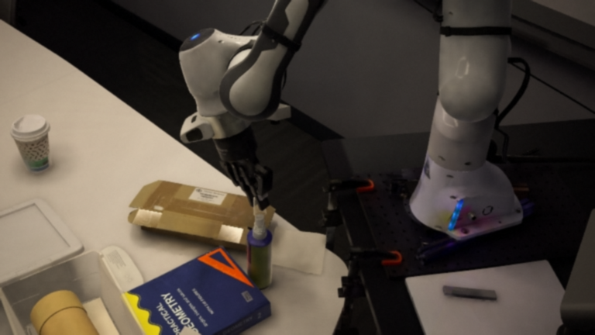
(1) How far does the coffee cup @ (38, 155) lie from the point of view of this shot?
A: 2.7 ft
B: 24.8 ft
C: 11.8 ft
D: 5.6 ft
Solution: D
(2) I need to know: is the white bin lid @ (34, 234) nearer the camera than pixel (417, 63) is?
A: No
B: Yes
Solution: B
(3) In terms of distance to the camera, which is greater: the bottle @ (263, 281) or pixel (479, 112)?
A: pixel (479, 112)
B: the bottle @ (263, 281)
Solution: B
(4) What depth does the camera see the white tissue @ (300, 253) at?
A: 3.0 ft
B: 5.2 ft
C: 1.8 ft
Solution: B
(5) What's the 3D distance the bottle @ (263, 281) to the coffee cup @ (38, 155)?
A: 2.1 ft
B: 4.2 ft
C: 1.1 ft
D: 0.5 ft
Solution: A
(6) please estimate depth for the brown cardboard box @ (168, 215)
A: 5.1 ft
B: 3.5 ft
C: 2.4 ft
Solution: A
(7) Does pixel (303, 94) lie farther from the camera than pixel (108, 168)?
A: No
B: Yes
Solution: B
(8) Compare pixel (388, 164) with pixel (338, 12): which one is closer to the camera?
A: pixel (388, 164)
B: pixel (338, 12)
Solution: A
